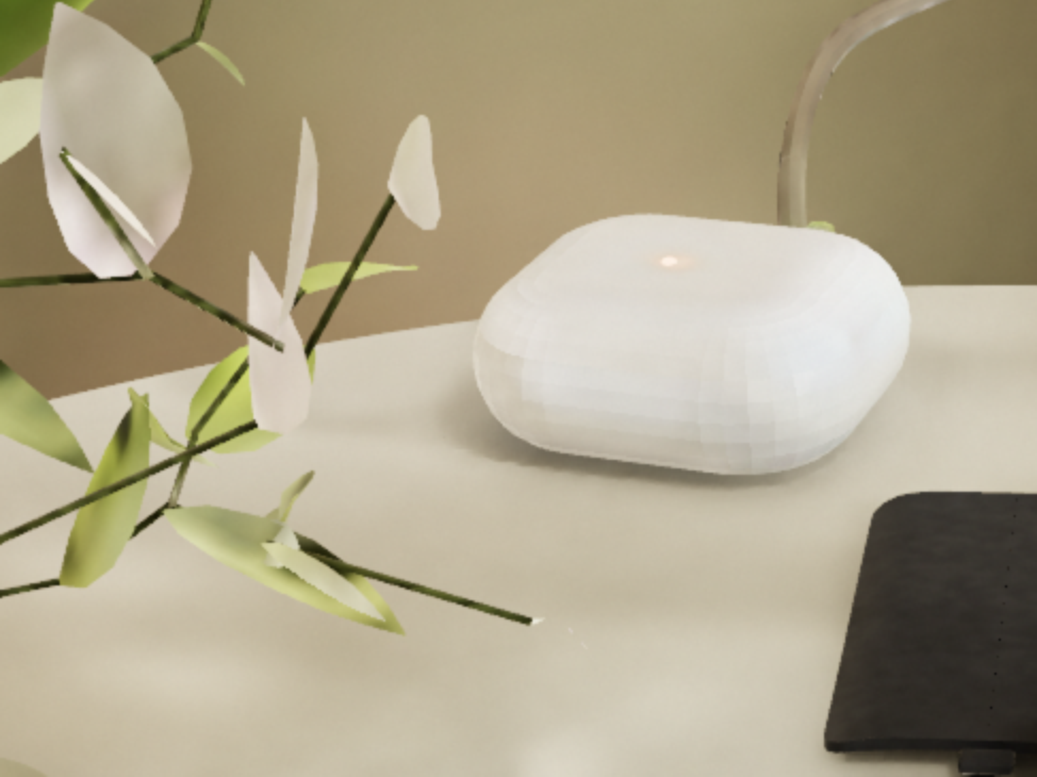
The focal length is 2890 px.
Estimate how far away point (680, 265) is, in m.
0.378
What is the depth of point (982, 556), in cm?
33.7
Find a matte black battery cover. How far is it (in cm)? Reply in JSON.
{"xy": [940, 590], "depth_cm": 33.1}
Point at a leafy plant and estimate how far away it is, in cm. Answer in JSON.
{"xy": [128, 171], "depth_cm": 12.7}
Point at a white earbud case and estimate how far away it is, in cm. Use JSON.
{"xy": [597, 360], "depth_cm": 36.3}
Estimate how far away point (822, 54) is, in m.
0.475
